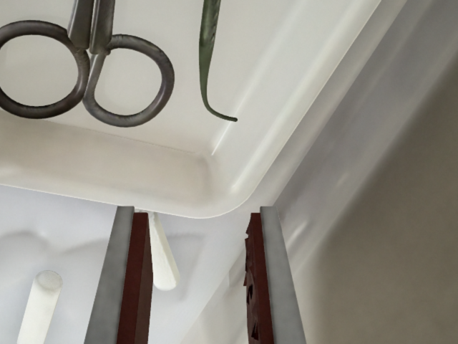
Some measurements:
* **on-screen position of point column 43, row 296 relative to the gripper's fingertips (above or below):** below
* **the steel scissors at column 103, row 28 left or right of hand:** left
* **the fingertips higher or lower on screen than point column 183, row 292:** higher
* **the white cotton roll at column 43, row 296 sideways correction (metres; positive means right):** -0.052
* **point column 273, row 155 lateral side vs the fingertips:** right
